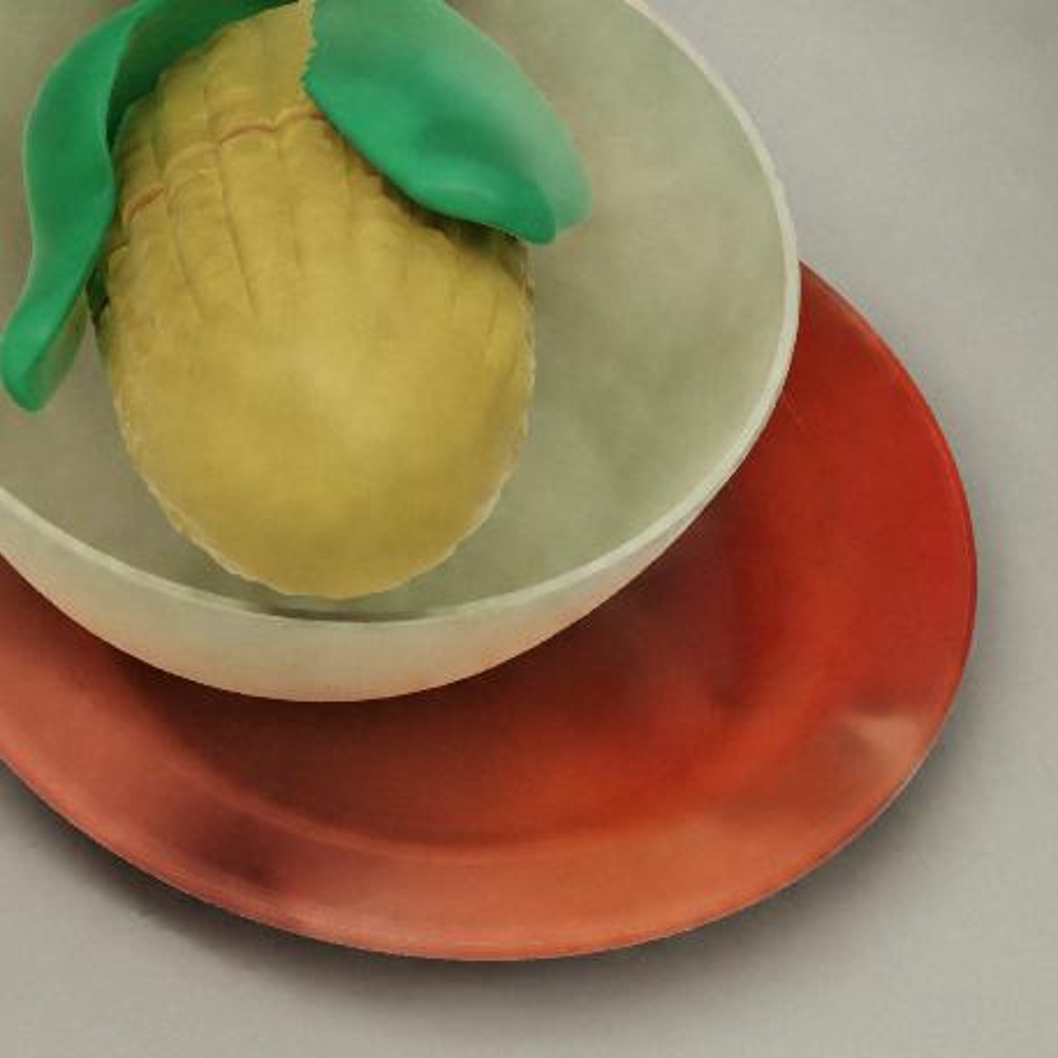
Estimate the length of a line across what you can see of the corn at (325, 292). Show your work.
Actual size ≈ 4.4 cm
Edge pixels: (32, 257), (532, 318)
Size in the image = √((532 − 32)² + (318 − 257)²) = 504 px
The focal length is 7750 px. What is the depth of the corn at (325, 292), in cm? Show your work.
Distance from the camera = focal length × actual size ÷ size in the image = 7750 × 4.4 ÷ 504 = 67.7 cm
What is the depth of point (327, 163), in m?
0.643
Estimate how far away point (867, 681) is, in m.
0.689
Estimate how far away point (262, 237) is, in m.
0.635
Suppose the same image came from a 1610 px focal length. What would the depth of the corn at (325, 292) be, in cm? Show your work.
Distance from the camera = focal length × actual size ÷ size in the image = 1610 × 4.4 ÷ 504 = 14.1 cm
